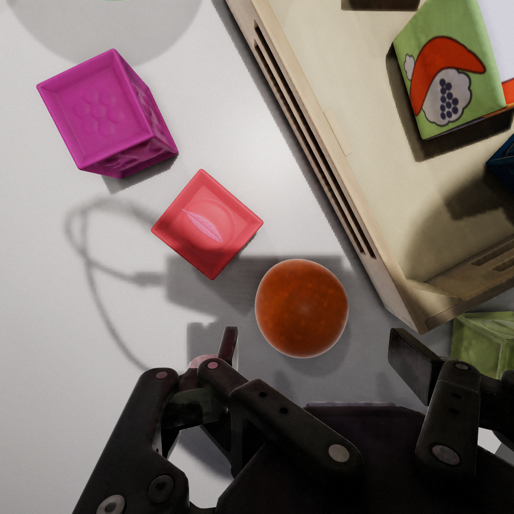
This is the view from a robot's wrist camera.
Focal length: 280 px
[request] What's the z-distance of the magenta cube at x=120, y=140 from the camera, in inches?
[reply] 6.8 in
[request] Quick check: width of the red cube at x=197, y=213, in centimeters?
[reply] 5.4 cm
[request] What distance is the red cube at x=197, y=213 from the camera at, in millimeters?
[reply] 182 mm
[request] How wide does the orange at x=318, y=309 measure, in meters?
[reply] 0.065 m
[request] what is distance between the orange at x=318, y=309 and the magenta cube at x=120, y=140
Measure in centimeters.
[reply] 16.5 cm
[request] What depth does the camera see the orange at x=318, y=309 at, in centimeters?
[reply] 17.7 cm
